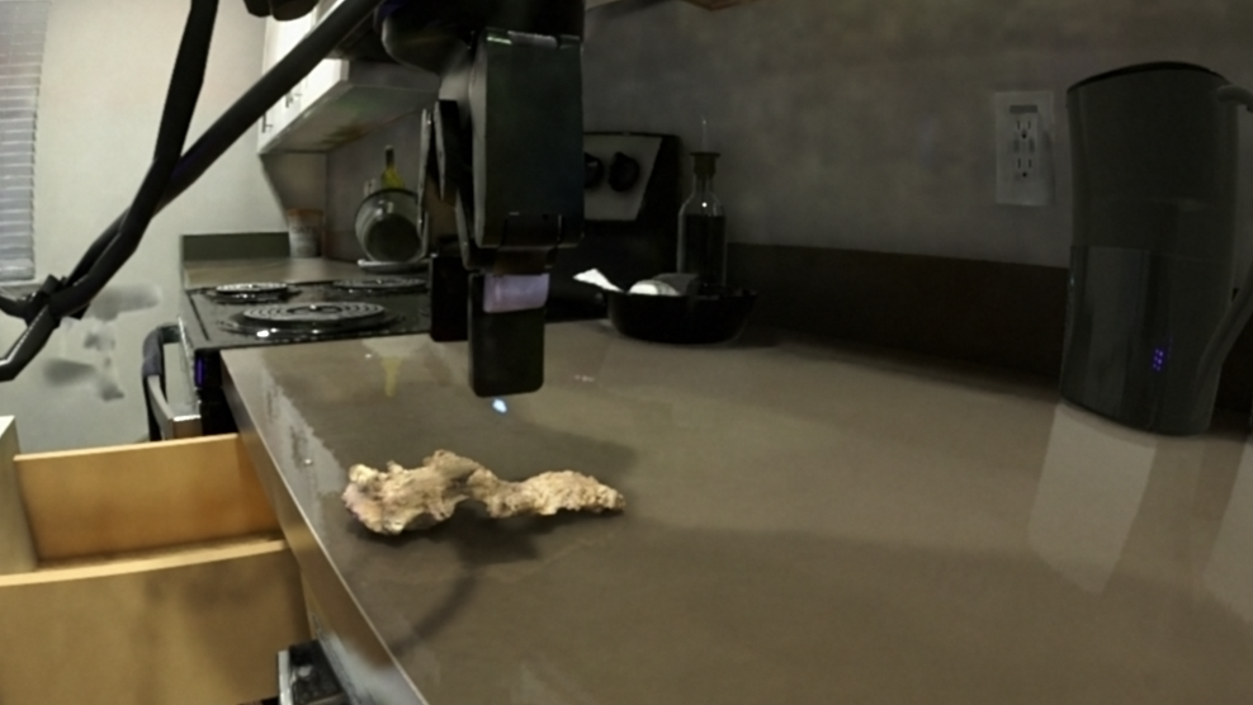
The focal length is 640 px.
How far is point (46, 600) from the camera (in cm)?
25.3
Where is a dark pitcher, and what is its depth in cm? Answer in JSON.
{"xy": [1121, 327], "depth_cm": 33.5}
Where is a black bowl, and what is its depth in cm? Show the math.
Location: (719, 317)
Edge pixels: (607, 312), (749, 315)
Span in pixels = sqrt((749 - 607)**2 + (315 - 312)**2) = 142 px
Physical span ~ 14.9 cm
Distance = focal length * physical span / span in pixels = 640 * 14.9 / 142 = 67.2 cm
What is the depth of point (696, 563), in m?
0.212
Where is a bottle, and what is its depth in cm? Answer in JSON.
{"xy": [695, 219], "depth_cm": 79.5}
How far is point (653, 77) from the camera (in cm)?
95.3
